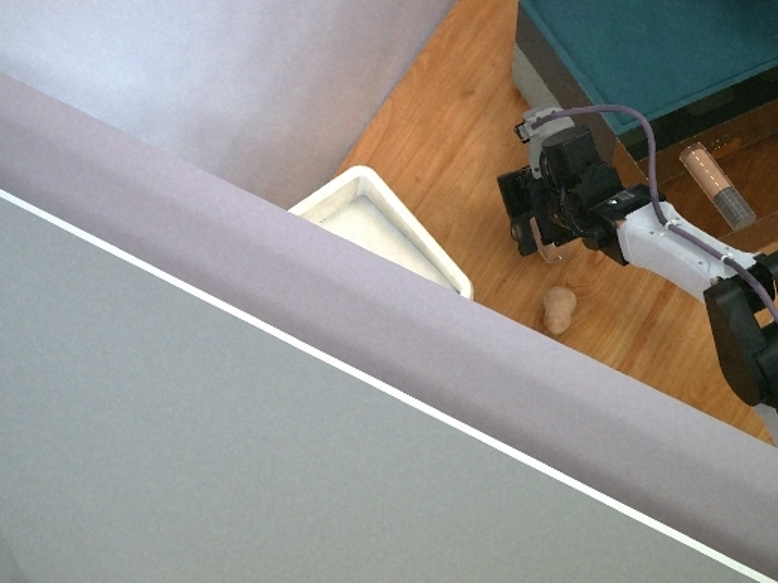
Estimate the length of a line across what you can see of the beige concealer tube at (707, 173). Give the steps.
Real size ≈ 7.0 cm
Endpoints: (687, 146), (721, 191)
Size in the image = √((721 − 687)² + (191 − 146)²) = 56 px
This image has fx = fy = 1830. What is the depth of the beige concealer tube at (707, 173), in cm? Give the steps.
Distance = focal length × real size / size in the image = 1830 × 7.0 / 56 = 228.8 cm
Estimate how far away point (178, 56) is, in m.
1.77
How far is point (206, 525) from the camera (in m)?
1.50
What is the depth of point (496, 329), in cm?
115.5
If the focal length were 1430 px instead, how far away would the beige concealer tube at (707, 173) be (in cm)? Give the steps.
Distance = focal length × real size / size in the image = 1430 × 7.0 / 56 = 178.8 cm
